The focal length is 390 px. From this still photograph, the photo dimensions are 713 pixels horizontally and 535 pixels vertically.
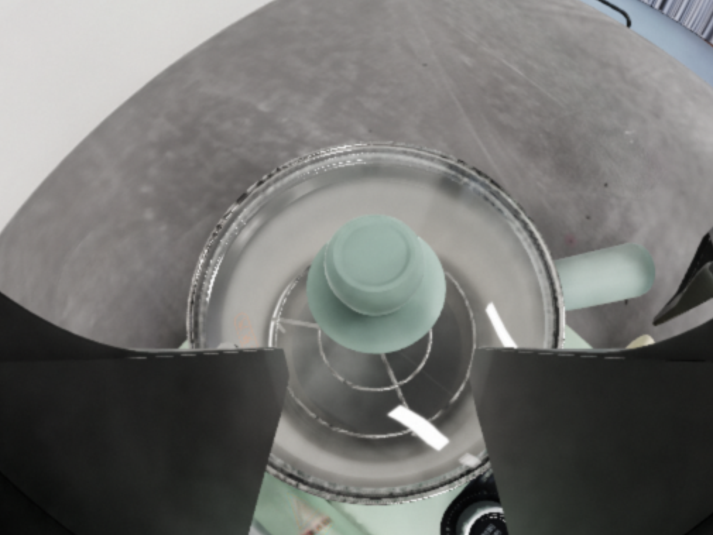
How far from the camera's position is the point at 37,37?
28.1cm

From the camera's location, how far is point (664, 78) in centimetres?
41.3

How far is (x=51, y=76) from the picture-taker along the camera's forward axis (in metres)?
0.328

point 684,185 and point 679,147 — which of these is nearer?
point 684,185

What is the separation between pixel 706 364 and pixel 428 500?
21.3 cm

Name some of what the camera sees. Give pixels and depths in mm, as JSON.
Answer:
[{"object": "green pot", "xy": [602, 281], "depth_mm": 173}]

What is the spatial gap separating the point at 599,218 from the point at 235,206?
0.324 m

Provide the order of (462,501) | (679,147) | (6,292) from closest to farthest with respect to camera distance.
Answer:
(462,501) < (6,292) < (679,147)

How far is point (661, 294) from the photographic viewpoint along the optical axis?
28.9 cm

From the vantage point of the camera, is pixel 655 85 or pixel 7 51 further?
pixel 655 85

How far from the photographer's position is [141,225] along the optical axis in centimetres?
34.7

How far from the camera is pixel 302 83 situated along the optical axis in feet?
1.338

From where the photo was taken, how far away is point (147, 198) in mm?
360

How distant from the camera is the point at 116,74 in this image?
0.402 metres

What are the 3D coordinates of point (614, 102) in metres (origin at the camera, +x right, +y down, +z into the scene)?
(0.318, -0.212, 0.387)

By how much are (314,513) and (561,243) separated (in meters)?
0.289

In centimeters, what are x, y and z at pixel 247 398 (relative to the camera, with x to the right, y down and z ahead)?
(-2.3, 2.7, 7.6)

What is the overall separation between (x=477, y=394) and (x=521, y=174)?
0.305 metres
